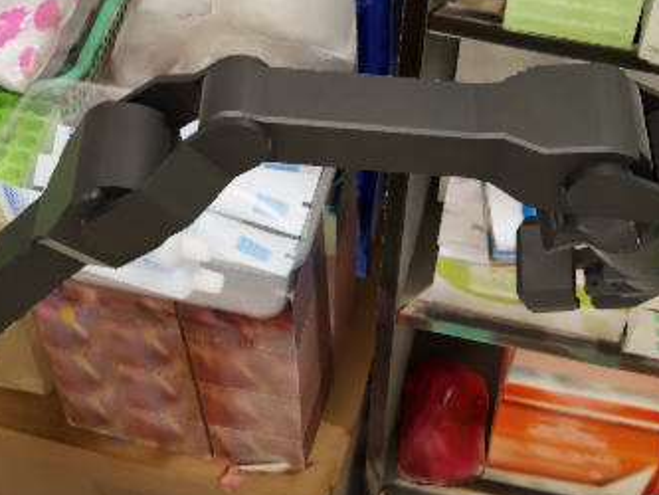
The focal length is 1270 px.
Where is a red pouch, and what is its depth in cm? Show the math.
Pixel: (456, 436)
Opposite edges: (438, 484), (446, 358)
Size in the image = √((446 - 438)² + (484 - 358)²) = 126 px
True size ≈ 13.3 cm
Depth = focal length × true size / size in the image = 1270 × 13.3 / 126 = 134.1 cm
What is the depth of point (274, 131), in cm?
63.4
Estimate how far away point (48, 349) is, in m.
1.138
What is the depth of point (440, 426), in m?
1.295
